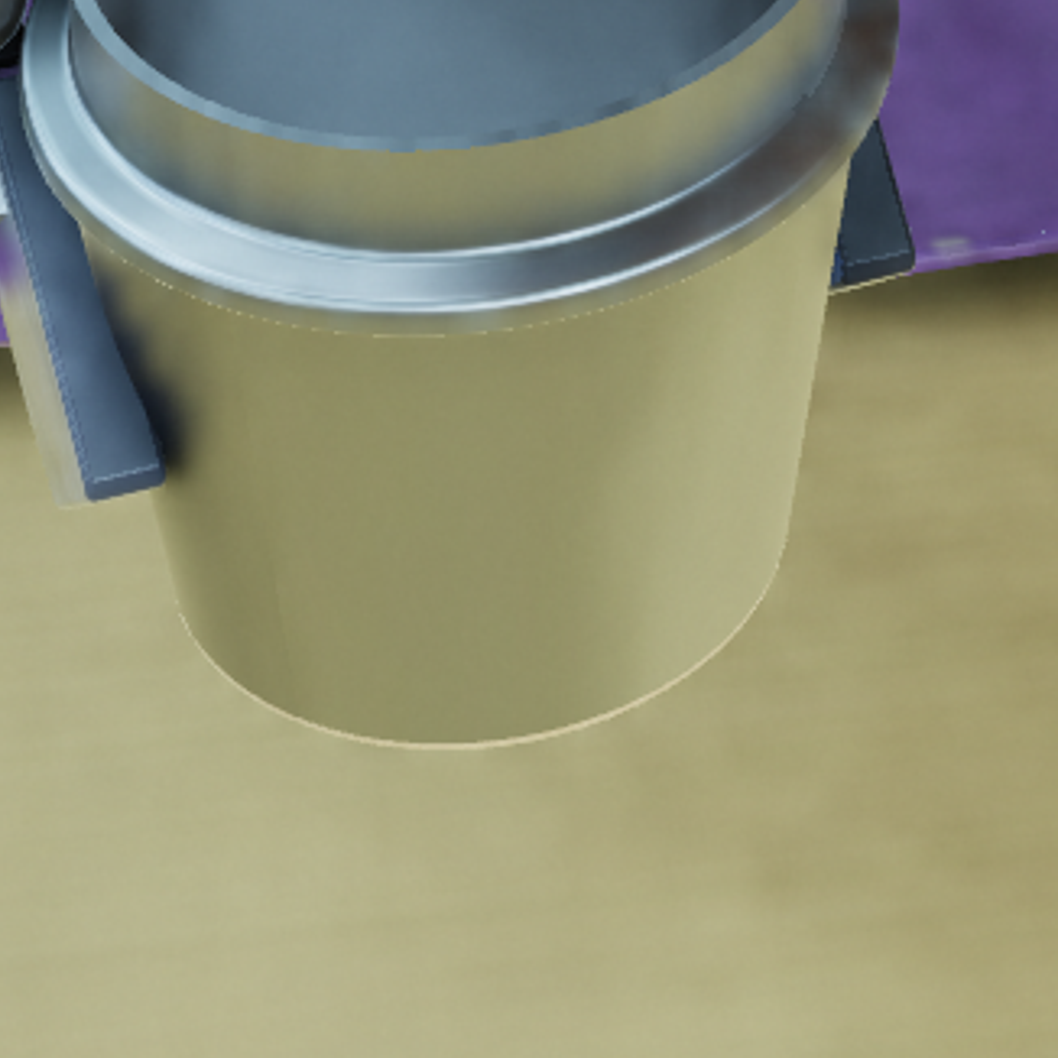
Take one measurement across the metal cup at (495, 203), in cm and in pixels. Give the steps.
True size ≈ 6.7 cm
Edge pixels: (110, 326), (892, 77)
Size in pixels = √((892 - 110)² + (326 - 77)²) = 821 px
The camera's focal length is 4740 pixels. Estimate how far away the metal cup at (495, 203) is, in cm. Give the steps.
Depth = focal length · true size / size in pixels = 4740 · 6.7 / 821 = 38.7 cm
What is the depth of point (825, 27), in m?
0.384
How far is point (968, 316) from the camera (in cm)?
54.8
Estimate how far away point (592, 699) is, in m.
0.414
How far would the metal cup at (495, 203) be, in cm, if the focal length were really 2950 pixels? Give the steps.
Depth = focal length · true size / size in pixels = 2950 · 6.7 / 821 = 24.1 cm
